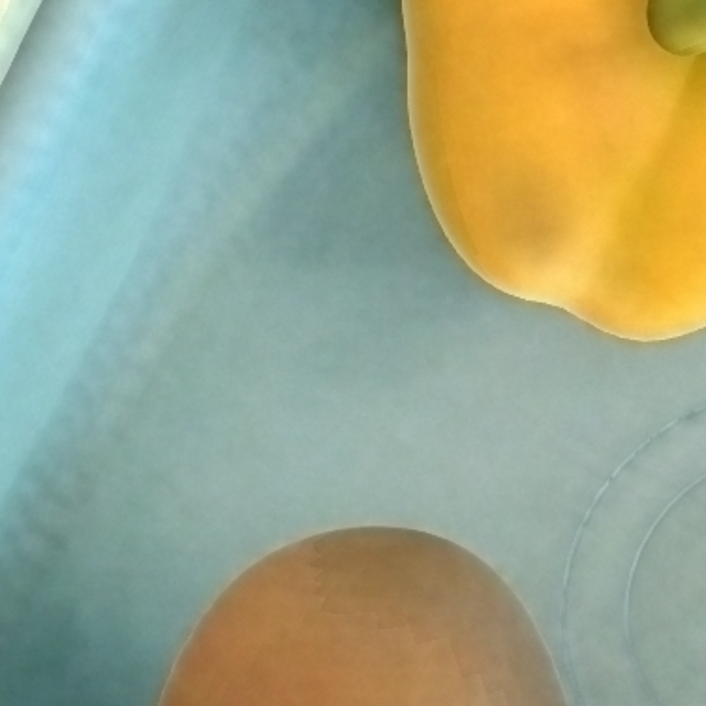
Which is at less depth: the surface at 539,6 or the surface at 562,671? the surface at 539,6
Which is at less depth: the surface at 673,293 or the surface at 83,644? the surface at 673,293
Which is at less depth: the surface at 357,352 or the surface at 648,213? the surface at 648,213
